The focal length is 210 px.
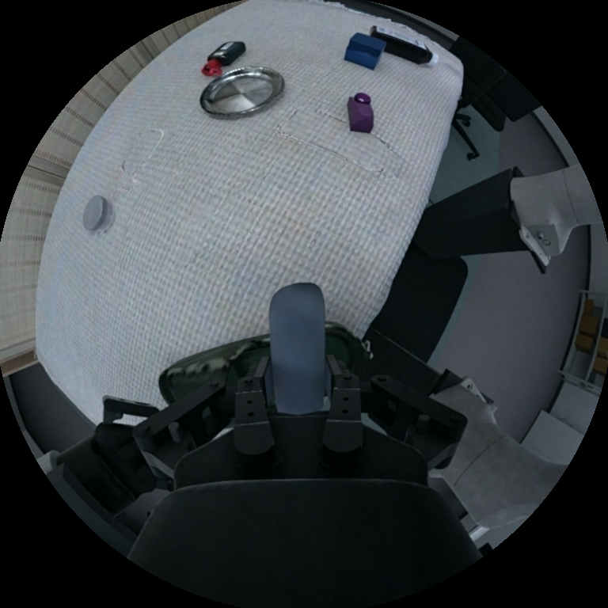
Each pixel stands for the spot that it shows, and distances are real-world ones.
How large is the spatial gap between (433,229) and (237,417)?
2.248 feet

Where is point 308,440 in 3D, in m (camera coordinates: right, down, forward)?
(0.002, 0.047, 0.064)

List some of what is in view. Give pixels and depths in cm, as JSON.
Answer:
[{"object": "purple block", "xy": [359, 106], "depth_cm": 19.8}, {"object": "blue-grey utensil", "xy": [302, 344], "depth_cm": 14.4}, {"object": "plate", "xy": [237, 89], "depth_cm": 21.7}]

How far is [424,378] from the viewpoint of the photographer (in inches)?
12.39

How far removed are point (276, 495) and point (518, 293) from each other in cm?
197.3

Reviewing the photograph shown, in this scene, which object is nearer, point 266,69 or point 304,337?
point 304,337

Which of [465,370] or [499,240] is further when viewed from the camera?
[465,370]

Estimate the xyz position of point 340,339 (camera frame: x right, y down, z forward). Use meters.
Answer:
(0.042, 0.042, 0.247)

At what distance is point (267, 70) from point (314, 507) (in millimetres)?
469

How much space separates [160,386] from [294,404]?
0.714 feet

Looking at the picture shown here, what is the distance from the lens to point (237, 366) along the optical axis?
246mm

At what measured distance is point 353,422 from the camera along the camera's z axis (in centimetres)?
6.2

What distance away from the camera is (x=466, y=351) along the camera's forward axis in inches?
42.50

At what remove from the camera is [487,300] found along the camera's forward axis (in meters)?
1.047

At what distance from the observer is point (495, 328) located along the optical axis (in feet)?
3.531

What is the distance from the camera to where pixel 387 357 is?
463 millimetres

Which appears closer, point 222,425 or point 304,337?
point 222,425

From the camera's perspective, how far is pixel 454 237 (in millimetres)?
493
